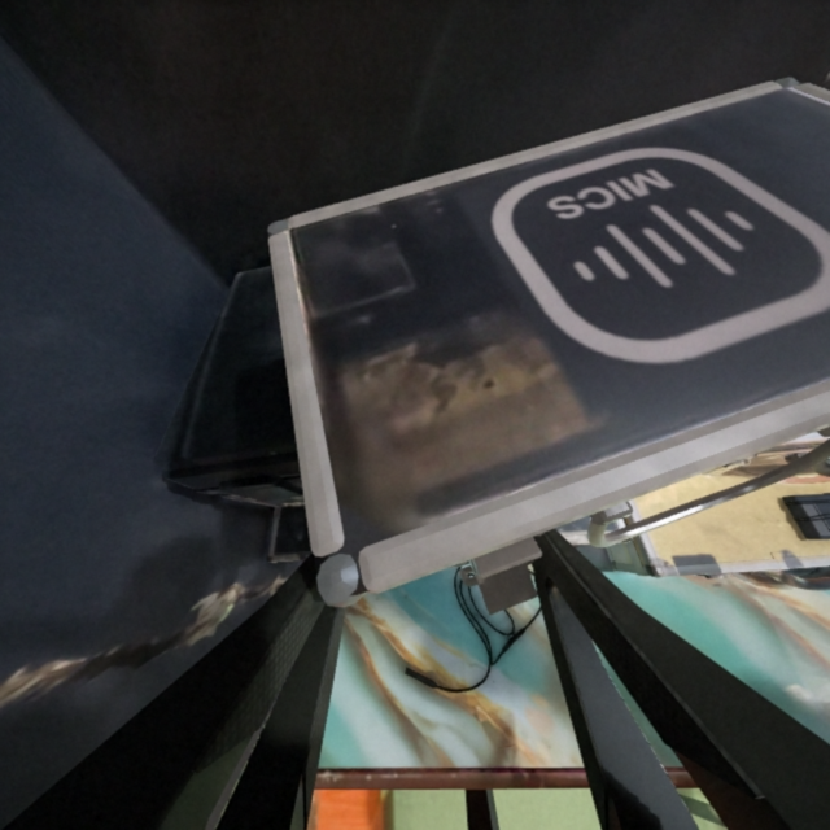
### Along the gripper's forward direction, how far do the fingertips have left to the silver framed black case near (538, 381)? Tell me briefly.
0.3 inches from the fingertips.

### Along the gripper's forward direction, how far do the fingertips have left to the point at (319, 357)? Tell me briefly.
0.8 inches from the fingertips.

### Along the gripper's forward direction, how far do the fingertips have left to the black cable near (492, 663)? Tell me briefly.
3.8 inches from the fingertips.

